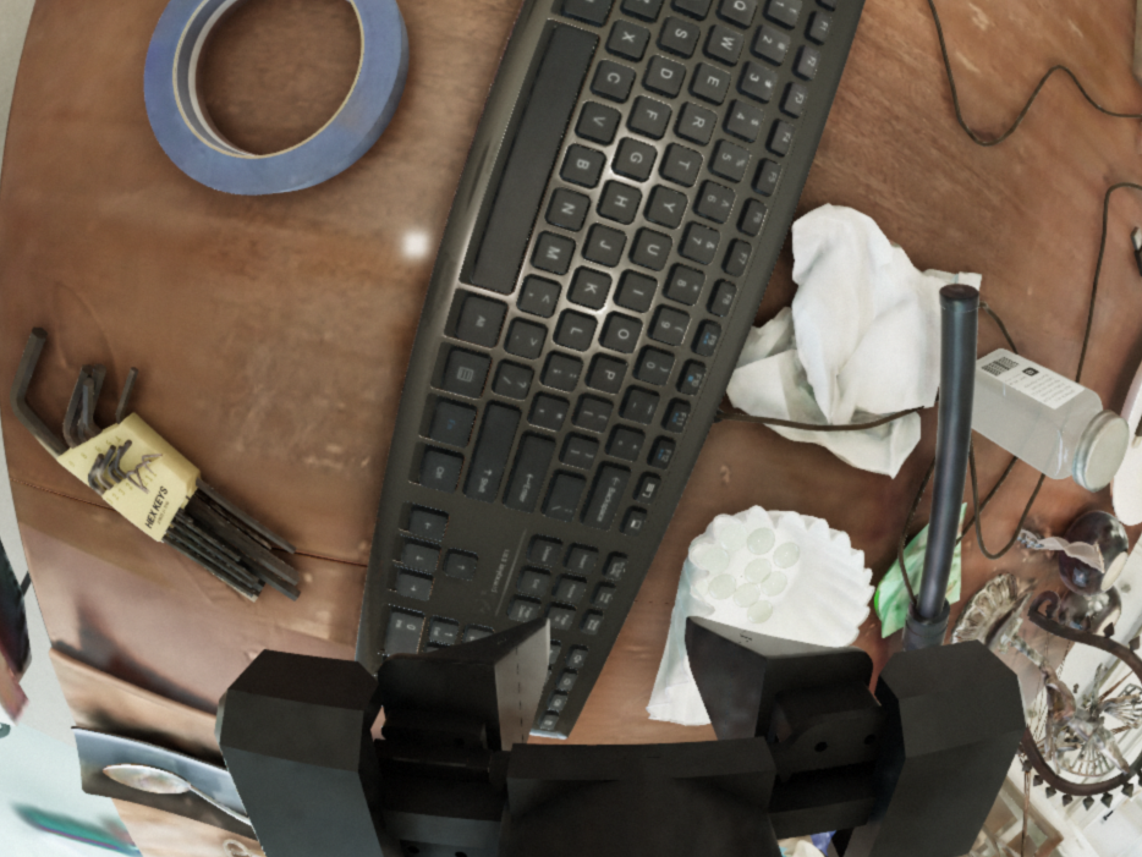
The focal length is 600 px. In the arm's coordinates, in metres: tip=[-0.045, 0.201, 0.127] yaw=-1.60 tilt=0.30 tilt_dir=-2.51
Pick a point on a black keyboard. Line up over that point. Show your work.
Black keyboard: pixel (710, 66)
Going straight down, the gripper lands at: (575, 501)
Gap right in the picture ~ 0.057 m
Gap up in the picture ~ 0.193 m
Picture right, in the arm's axes = (cos(yaw), sin(yaw)) = (cos(-1.60), sin(-1.60)) = (-0.029, -1.000)
Picture up, in the arm's axes = (-sin(yaw), cos(yaw)) = (1.000, -0.029)
Move = gap right * picture right + gap up * picture up = 0.057 * (-0.029, -1.000) + 0.193 * (1.000, -0.029) = (0.191, -0.063) m
Target = tip + move = (-0.045, 0.201) + (0.191, -0.063) = (0.146, 0.138) m
Length of the move = sqrt(0.191**2 + (-0.063)**2) = 0.201 m
Lined up before moving (within 0.02 m)? 0.201 >= 0.02, so no
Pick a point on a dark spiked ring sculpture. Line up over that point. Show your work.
Dark spiked ring sculpture: pixel (979, 614)
Going straight down, the gripper lands at: (575, 501)
Gap right in the picture ~ 0.341 m
Gap up in the picture ~ -0.168 m
Picture right, in the arm's axes = (cos(yaw), sin(yaw)) = (cos(-1.60), sin(-1.60)) = (-0.029, -1.000)
Picture up, in the arm's axes = (-sin(yaw), cos(yaw)) = (1.000, -0.029)
Move = gap right * picture right + gap up * picture up = 0.341 * (-0.029, -1.000) + (-0.168) * (1.000, -0.029) = (-0.178, -0.336) m
Target = tip + move = (-0.045, 0.201) + (-0.178, -0.336) = (-0.223, -0.135) m
Length of the move = sqrt((-0.178)**2 + (-0.336)**2) = 0.380 m
Lined up before moving (within 0.02 m)? 0.380 >= 0.02, so no
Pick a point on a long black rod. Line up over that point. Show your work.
Long black rod: pixel (962, 323)
Going straight down, the gripper lands at: (575, 501)
Gap right in the picture ~ 0.175 m
Gap up in the picture ~ 0.091 m
Picture right, in the arm's axes = (cos(yaw), sin(yaw)) = (cos(-1.60), sin(-1.60)) = (-0.029, -1.000)
Picture up, in the arm's axes = (-sin(yaw), cos(yaw)) = (1.000, -0.029)
Move = gap right * picture right + gap up * picture up = 0.175 * (-0.029, -1.000) + 0.091 * (1.000, -0.029) = (0.086, -0.178) m
Target = tip + move = (-0.045, 0.201) + (0.086, -0.178) = (0.041, 0.023) m
Length of the move = sqrt(0.086**2 + (-0.178)**2) = 0.198 m
Lined up before moving (within 0.02 m)? 0.198 >= 0.02, so no
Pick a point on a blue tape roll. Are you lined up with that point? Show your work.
Blue tape roll: pixel (197, 137)
Going straight down, the gripper lands at: (575, 501)
Gap right in the picture ~ -0.149 m
Gap up in the picture ~ 0.174 m
Picture right, in the arm's axes = (cos(yaw), sin(yaw)) = (cos(-1.60), sin(-1.60)) = (-0.029, -1.000)
Picture up, in the arm's axes = (-sin(yaw), cos(yaw)) = (1.000, -0.029)
Move = gap right * picture right + gap up * picture up = -0.149 * (-0.029, -1.000) + 0.174 * (1.000, -0.029) = (0.178, 0.144) m
Target = tip + move = (-0.045, 0.201) + (0.178, 0.144) = (0.133, 0.345) m
Length of the move = sqrt(0.178**2 + 0.144**2) = 0.229 m
Lined up (within 0.02 m)? 0.229 >= 0.02, so no
